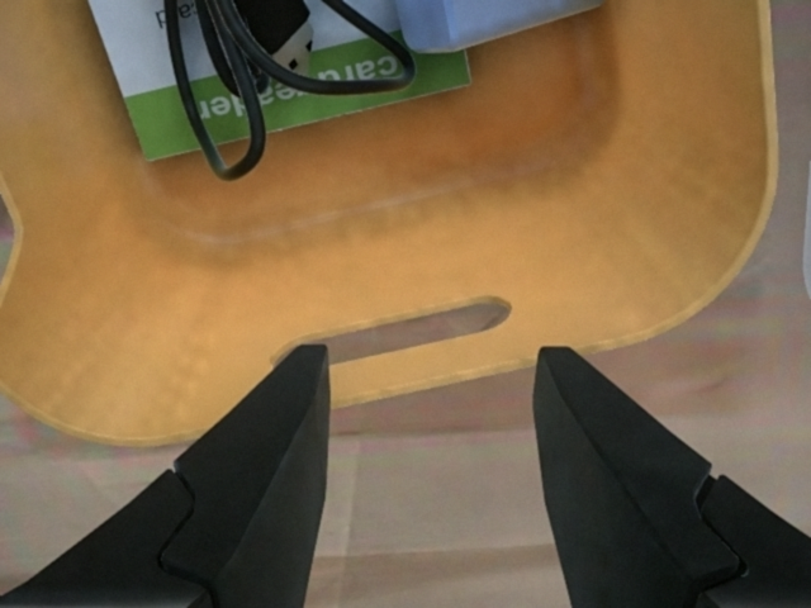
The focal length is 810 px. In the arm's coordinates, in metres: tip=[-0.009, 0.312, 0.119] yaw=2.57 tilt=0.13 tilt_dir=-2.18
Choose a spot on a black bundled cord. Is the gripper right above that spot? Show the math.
Black bundled cord: at (236, 39)
Spot straight below the gripper: (415, 198)
Offset right in the picture ≈ -0.033 m
Offset up in the picture ≈ 0.043 m
Picture right, in the arm's axes = (cos(yaw), sin(yaw)) = (cos(2.57), sin(2.57)) = (-0.841, 0.541)
Picture up, in the arm's axes = (-sin(yaw), cos(yaw)) = (-0.541, -0.841)
Move = offset right × picture right + offset up × picture up = -0.033 × (-0.841, 0.541) + 0.043 × (-0.541, -0.841) = (0.004, -0.054) m
Target = tip + move = (-0.009, 0.312) + (0.004, -0.054) = (-0.005, 0.258) m
Length of the move = √(0.004² + (-0.054)²) = 0.054 m
Lined up (within 0.02 m)? 0.054 ≥ 0.02, so no
